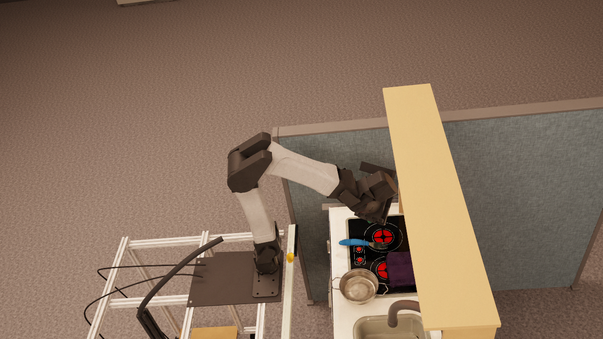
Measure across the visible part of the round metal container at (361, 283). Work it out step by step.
True span ≈ 9.9 cm
Edges: (351, 269), (367, 303)
Span in the image = √((367 − 351)² + (303 − 269)²) = 38 px
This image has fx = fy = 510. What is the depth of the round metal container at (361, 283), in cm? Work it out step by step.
Depth = focal length × true span ÷ span in the image = 510 × 9.9 ÷ 38 = 132.9 cm
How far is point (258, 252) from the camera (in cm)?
132.8
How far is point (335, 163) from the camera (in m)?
1.546
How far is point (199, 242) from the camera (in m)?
1.572
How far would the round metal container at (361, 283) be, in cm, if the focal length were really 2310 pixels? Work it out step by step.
Depth = focal length × true span ÷ span in the image = 2310 × 9.9 ÷ 38 = 601.8 cm
